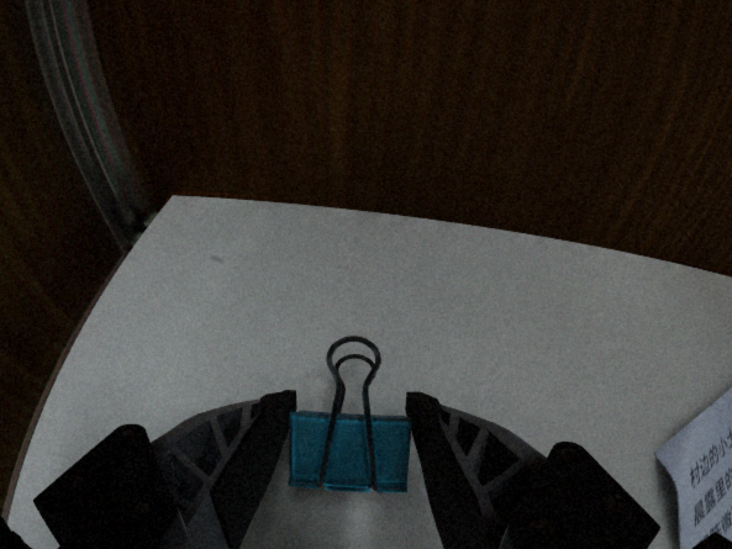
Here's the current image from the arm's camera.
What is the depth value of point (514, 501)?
About 6.1 centimeters.
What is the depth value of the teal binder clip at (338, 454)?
About 10.3 centimeters.
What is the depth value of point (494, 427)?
About 7.8 centimeters.
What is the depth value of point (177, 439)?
About 6.4 centimeters.
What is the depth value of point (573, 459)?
About 5.0 centimeters.
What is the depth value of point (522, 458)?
About 6.3 centimeters.
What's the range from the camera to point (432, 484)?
About 7.8 centimeters.
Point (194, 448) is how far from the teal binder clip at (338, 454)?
About 5.1 centimeters.
